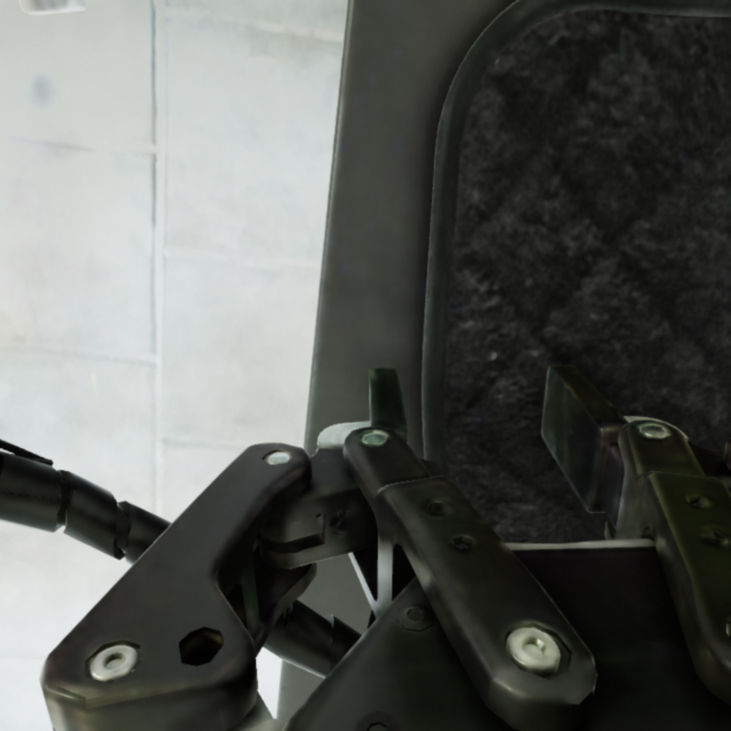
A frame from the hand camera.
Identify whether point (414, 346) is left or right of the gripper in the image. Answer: left
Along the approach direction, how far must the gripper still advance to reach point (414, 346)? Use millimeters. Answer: 17 mm
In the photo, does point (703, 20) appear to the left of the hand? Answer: no
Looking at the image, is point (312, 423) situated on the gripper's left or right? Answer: left
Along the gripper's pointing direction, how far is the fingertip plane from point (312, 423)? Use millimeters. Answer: 17 mm
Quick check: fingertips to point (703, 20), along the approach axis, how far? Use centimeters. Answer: 1.0 cm
